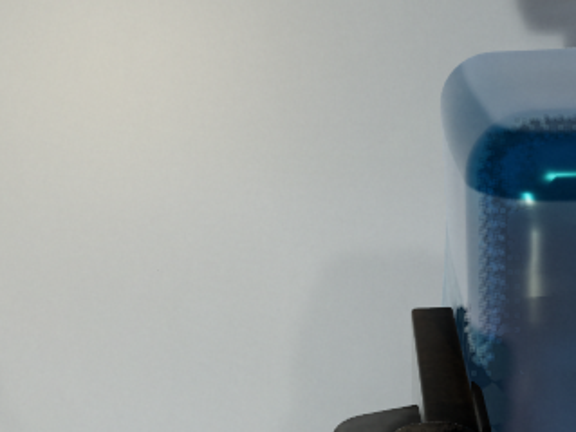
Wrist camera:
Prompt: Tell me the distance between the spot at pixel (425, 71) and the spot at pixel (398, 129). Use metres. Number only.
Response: 0.019

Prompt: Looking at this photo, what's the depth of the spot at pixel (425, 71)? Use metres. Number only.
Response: 0.326

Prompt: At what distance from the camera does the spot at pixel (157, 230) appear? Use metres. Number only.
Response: 0.346

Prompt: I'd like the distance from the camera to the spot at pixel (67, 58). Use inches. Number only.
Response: 13.0

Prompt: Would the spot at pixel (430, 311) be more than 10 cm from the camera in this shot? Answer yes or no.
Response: Yes

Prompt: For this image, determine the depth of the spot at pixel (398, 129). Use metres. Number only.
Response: 0.332

